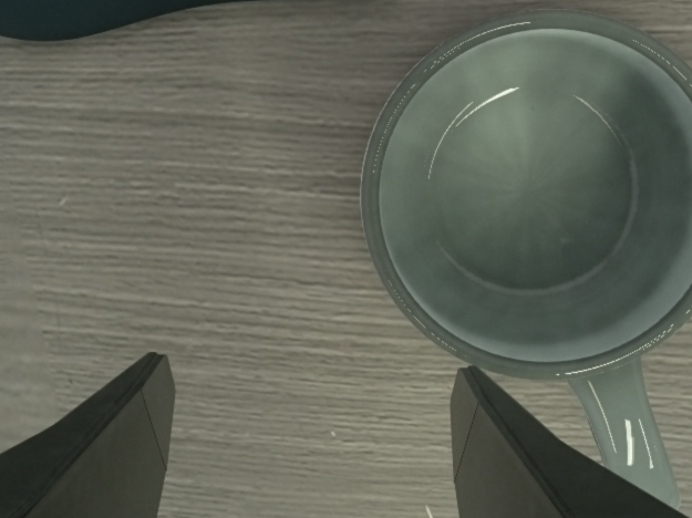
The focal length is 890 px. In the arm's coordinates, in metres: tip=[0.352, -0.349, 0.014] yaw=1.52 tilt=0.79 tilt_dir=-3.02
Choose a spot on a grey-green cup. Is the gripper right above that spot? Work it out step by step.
Grey-green cup: at (627, 172)
Going straight down, the gripper lands at: (382, 276)
Gap right in the image ~ 0.068 m
Gap up in the image ~ 0.029 m
Image right, in the arm's axes = (cos(yaw), sin(yaw)) = (cos(1.52), sin(1.52)) = (0.051, 0.999)
Image up, in the arm's axes = (-sin(yaw), cos(yaw)) = (-0.999, 0.051)
Move = gap right * image right + gap up * image up = 0.068 * (0.051, 0.999) + 0.029 * (-0.999, 0.051) = (-0.026, 0.069) m
Target = tip + move = (0.352, -0.349) + (-0.026, 0.069) = (0.326, -0.280) m
Distance to move = sqrt((-0.026)**2 + 0.069**2) = 0.074 m
Lined up (within 0.02 m)? 0.074 >= 0.02, so no
